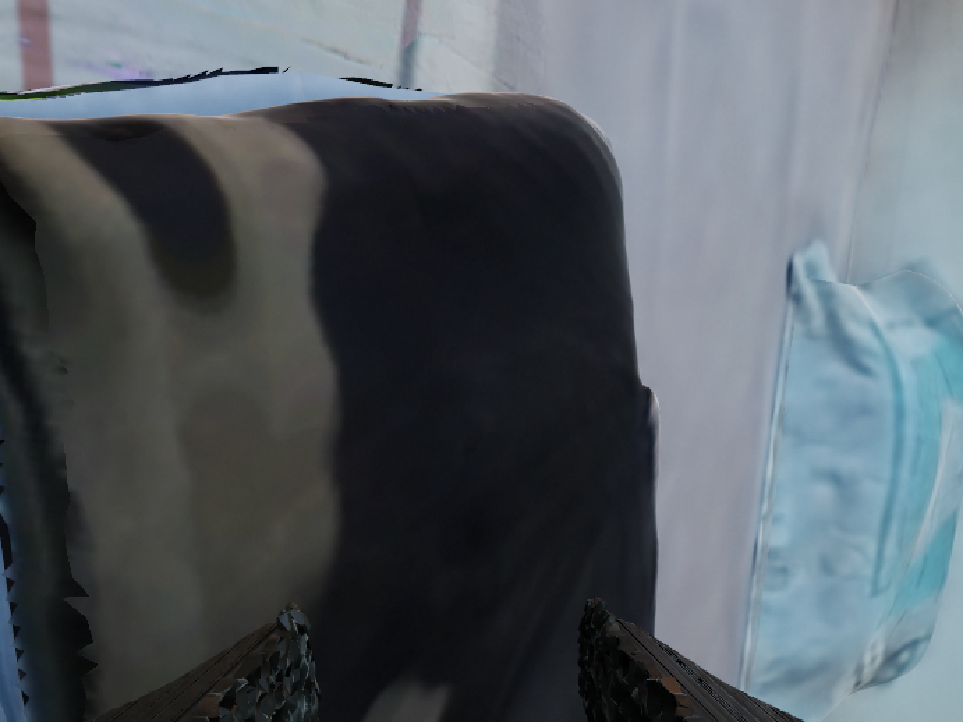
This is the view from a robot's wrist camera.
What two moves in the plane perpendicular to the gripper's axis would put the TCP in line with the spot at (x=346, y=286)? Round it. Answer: 2 centimetres to the left, then 4 centimetres up
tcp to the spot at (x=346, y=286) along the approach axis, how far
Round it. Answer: 6 centimetres
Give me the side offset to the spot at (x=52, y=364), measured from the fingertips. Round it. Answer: 6 centimetres to the left
